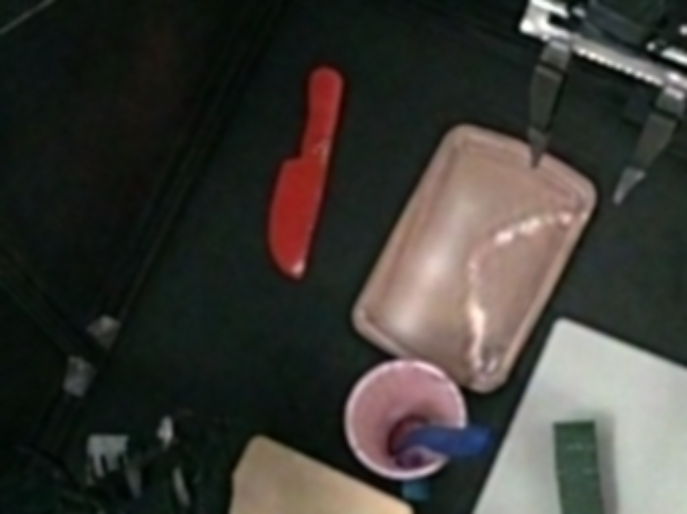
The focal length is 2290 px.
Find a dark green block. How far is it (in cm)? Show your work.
Pixel: (565, 484)
Edge pixels: (558, 489), (601, 485)
Size in the image = √((601 − 558)² + (489 − 485)²) = 43 px
Physical size ≈ 3.6 cm
Distance from the camera = focal length × physical size / size in the image = 2290 × 3.6 / 43 = 191.7 cm
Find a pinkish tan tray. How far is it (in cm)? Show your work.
Pixel: (498, 258)
Edge pixels: (401, 220), (548, 295)
Size in the image = √((548 − 401)² + (295 − 220)²) = 165 px
Physical size ≈ 14.8 cm
Distance from the camera = focal length × physical size / size in the image = 2290 × 14.8 / 165 = 205.4 cm
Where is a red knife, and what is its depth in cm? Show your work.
Pixel: (290, 227)
Edge pixels: (281, 265), (328, 67)
Size in the image = √((328 − 281)² + (265 − 67)²) = 204 px
Physical size ≈ 19.0 cm
Distance from the camera = focal length × physical size / size in the image = 2290 × 19.0 / 204 = 213.3 cm
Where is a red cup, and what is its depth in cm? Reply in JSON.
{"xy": [394, 398], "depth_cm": 196.0}
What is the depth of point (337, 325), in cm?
203.6
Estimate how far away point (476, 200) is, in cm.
206.5
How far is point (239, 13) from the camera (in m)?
2.08
